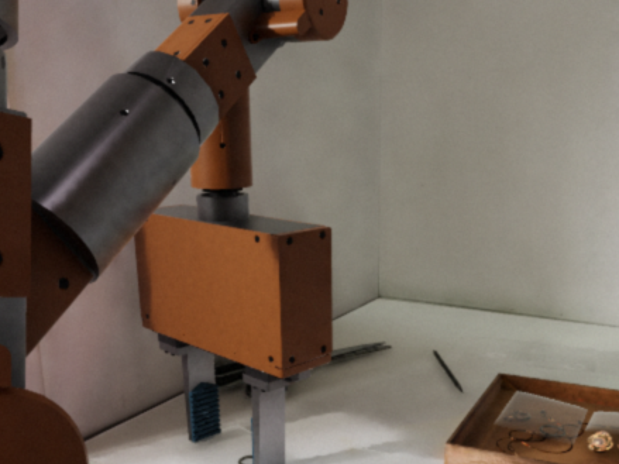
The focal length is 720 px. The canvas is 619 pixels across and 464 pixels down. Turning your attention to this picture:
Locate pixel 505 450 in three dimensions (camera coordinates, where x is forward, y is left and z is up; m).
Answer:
(0.504, -0.142, -0.159)

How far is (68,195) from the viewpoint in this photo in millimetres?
307

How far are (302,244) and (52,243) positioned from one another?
0.512 feet

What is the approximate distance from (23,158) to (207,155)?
8.43 inches

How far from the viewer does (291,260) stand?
42.1 centimetres

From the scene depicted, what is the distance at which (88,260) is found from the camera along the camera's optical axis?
31.8 cm

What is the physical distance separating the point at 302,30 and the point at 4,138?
199 millimetres

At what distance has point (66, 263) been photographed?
0.314 meters

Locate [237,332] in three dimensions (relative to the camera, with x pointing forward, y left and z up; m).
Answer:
(0.452, 0.045, -0.064)

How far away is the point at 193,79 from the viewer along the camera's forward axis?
36.5 centimetres

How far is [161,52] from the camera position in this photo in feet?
1.209

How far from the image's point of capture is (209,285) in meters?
0.467

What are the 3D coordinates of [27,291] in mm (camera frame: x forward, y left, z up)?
(244, 95, -21)

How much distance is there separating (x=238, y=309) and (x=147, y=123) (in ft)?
0.489

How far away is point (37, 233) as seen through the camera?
304 mm

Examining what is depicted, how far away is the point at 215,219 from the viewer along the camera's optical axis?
1.529ft
